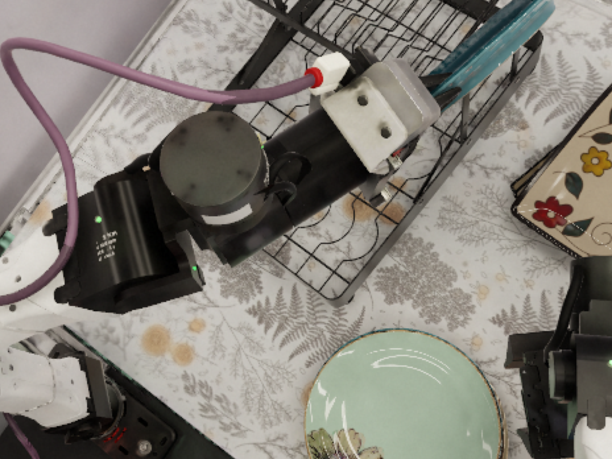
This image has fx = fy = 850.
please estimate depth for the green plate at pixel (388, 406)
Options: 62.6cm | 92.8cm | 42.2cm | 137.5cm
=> 92.8cm
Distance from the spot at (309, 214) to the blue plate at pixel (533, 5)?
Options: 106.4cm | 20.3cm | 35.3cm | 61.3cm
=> 20.3cm
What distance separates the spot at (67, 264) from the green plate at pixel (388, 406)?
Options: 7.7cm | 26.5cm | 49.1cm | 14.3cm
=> 49.1cm
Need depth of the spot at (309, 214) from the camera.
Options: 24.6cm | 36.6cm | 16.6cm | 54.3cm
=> 54.3cm
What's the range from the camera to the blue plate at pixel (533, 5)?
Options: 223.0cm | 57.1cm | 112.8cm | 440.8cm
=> 57.1cm
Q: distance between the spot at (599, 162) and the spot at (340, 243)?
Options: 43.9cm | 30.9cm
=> 30.9cm
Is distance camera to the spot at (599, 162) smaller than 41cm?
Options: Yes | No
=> No
